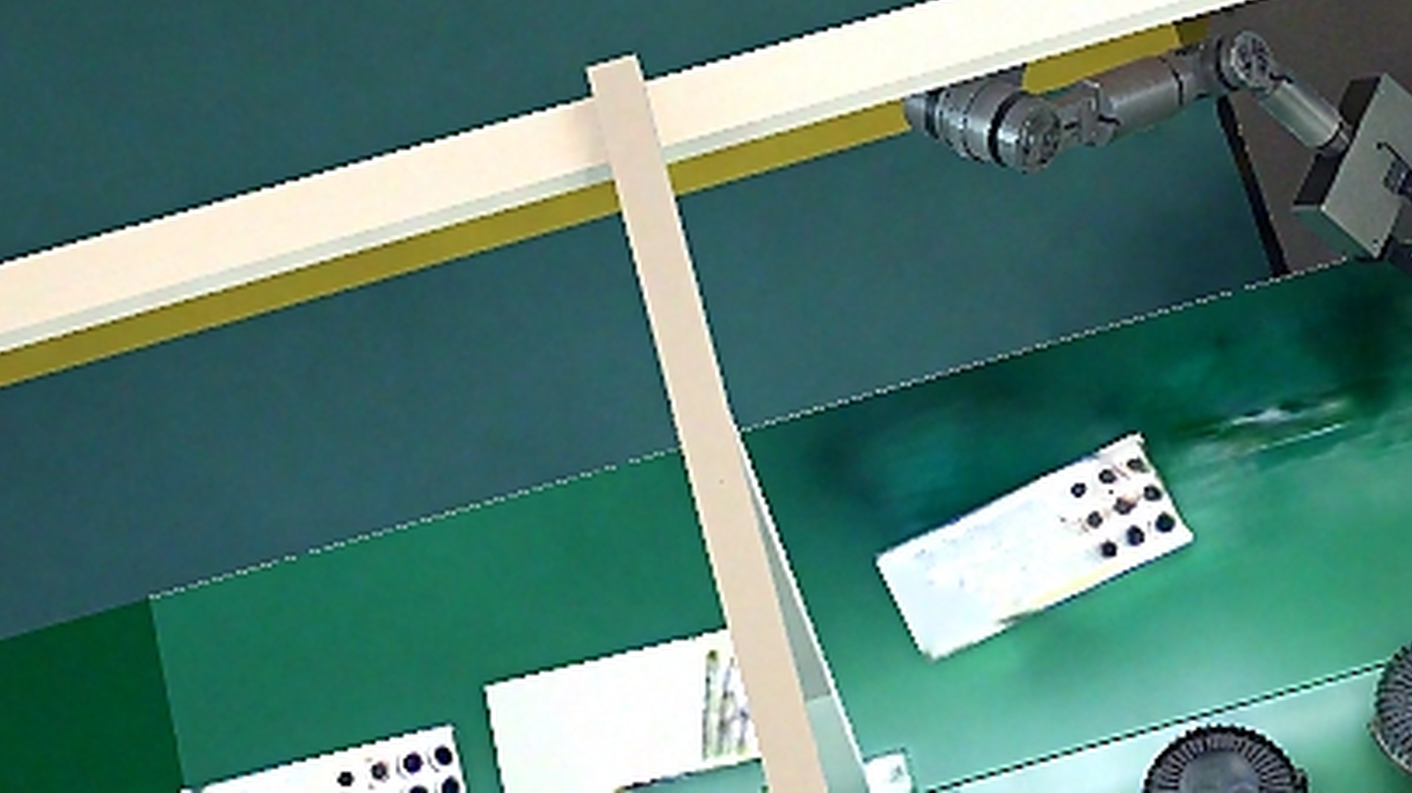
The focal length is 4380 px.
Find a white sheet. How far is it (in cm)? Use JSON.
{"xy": [1107, 526], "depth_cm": 421.3}
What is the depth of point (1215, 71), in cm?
395.9
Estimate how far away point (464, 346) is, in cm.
520.3
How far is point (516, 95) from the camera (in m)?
5.344
